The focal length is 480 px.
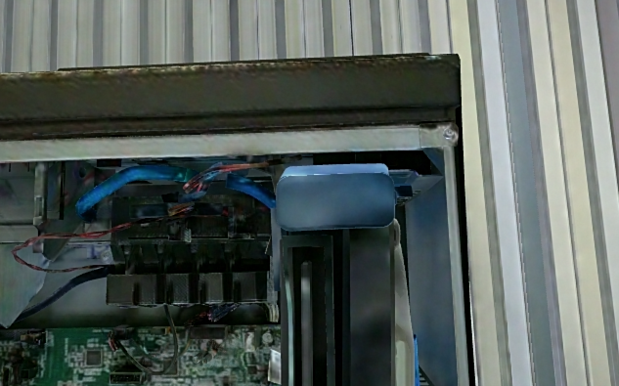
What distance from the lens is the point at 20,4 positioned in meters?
0.42

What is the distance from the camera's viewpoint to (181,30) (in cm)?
41.3

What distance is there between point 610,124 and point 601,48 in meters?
0.06

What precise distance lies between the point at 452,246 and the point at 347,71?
0.09 meters

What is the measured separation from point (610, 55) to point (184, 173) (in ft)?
1.17

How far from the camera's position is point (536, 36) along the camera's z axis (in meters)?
0.40

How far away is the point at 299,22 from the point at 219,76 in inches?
8.18

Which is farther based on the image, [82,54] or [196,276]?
[82,54]

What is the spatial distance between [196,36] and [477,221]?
28.0 cm

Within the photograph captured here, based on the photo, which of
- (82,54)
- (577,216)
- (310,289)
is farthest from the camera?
(82,54)

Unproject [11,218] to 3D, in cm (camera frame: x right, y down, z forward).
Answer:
(-18.1, 1.5, 29.2)

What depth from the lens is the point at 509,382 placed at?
1.229 feet

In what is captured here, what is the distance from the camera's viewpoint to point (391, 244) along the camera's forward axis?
0.238ft

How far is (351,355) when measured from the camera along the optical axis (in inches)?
2.74

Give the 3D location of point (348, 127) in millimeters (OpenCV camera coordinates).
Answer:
(18, -30, 220)

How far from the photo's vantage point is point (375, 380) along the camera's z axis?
0.07 m

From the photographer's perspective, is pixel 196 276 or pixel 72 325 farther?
pixel 72 325

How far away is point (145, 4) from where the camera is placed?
431 mm

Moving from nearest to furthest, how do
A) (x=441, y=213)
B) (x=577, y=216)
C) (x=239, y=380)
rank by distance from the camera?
(x=441, y=213), (x=239, y=380), (x=577, y=216)

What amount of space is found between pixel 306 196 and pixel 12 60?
0.45 m

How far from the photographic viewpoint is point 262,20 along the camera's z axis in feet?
1.35

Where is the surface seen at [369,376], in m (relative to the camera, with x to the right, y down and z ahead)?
(0.009, 0.026, 0.069)

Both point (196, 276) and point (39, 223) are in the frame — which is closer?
point (39, 223)
